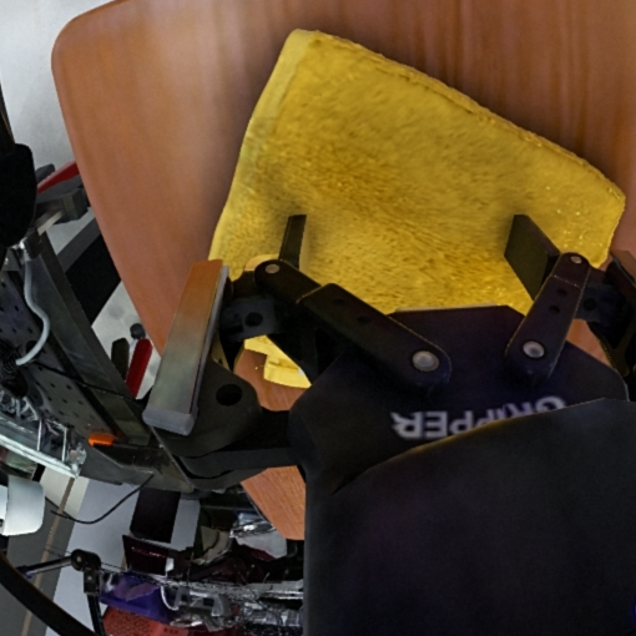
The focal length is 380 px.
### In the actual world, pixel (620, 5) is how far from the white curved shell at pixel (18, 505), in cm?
72.4 cm

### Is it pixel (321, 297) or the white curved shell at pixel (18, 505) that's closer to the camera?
Pixel (321, 297)

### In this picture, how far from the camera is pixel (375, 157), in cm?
12.0 cm

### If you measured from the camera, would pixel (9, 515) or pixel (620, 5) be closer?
Pixel (620, 5)

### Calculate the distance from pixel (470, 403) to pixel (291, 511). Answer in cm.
40.0 cm

